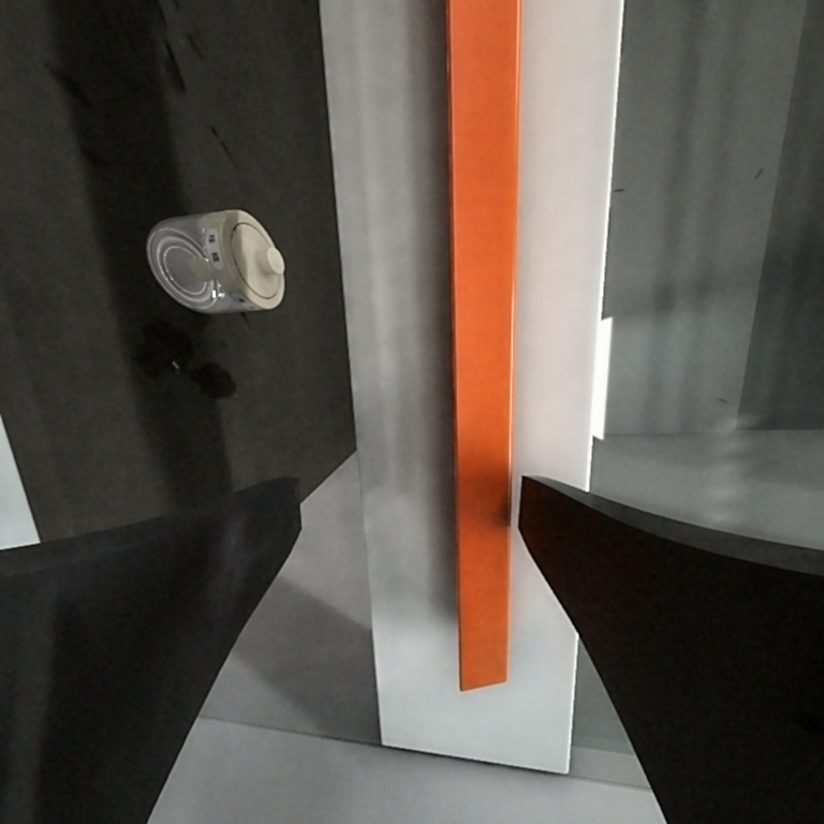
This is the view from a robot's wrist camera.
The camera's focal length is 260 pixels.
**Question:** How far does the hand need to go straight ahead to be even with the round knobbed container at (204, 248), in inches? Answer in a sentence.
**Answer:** The forward offset of the round knobbed container at (204, 248) from the gripper's fingertips along the approach axis is 5.5 inches.

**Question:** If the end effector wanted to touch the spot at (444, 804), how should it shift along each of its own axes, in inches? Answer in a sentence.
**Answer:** Using the gripper's own axes, the move from the fingertips to the spot at (444, 804) is 0.7 inches to the right, 7.2 inches down and 0.7 inches forward.

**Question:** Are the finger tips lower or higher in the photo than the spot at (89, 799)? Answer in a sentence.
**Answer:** In the photo, the finger tips appear higher than the spot at (89, 799).

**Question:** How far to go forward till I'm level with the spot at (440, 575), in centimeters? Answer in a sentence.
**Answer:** In the pointing direction, the distance still to close between the jaws and the spot at (440, 575) is 2.6 centimeters.

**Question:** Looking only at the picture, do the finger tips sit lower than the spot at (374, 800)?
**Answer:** No.

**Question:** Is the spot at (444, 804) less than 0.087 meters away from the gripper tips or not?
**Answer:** No

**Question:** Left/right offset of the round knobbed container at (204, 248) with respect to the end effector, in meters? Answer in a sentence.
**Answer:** Taken left-right from the claw, the round knobbed container at (204, 248) is located 0.164 meters to the left.

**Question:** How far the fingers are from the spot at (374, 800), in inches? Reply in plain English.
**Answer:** Straight-line range from the fingertips to the spot at (374, 800): 7.5 inches.

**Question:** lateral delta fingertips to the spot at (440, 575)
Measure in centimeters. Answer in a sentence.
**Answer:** I need to move sideways to line up with the spot at (440, 575), and the move is 1.5 centimeters to the right.

